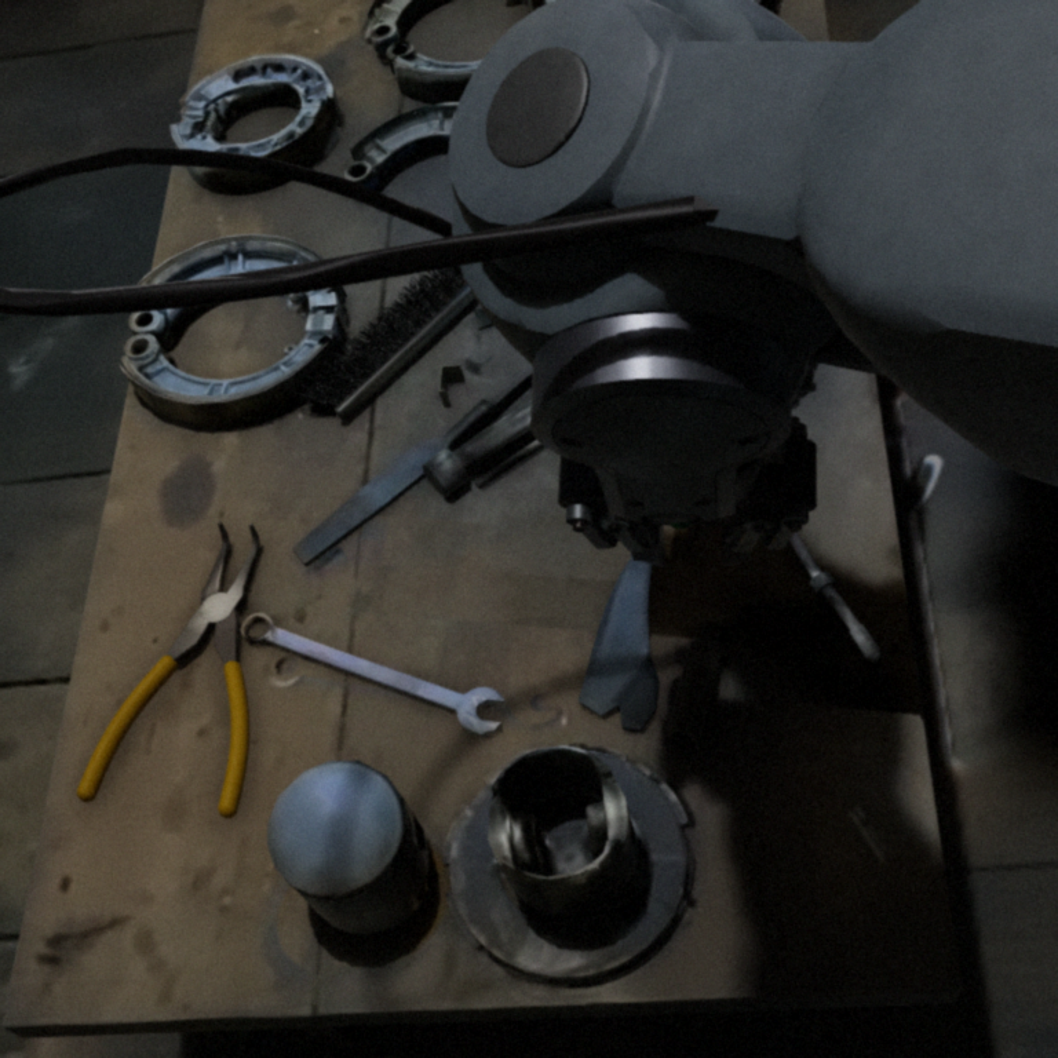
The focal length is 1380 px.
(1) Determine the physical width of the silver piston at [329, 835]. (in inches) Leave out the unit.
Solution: 3.1
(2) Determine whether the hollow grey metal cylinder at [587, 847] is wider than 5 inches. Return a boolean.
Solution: false
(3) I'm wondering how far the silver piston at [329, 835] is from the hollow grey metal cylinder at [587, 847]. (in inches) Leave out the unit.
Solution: 4.4
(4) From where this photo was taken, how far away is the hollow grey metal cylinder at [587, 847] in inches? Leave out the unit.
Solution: 23.5
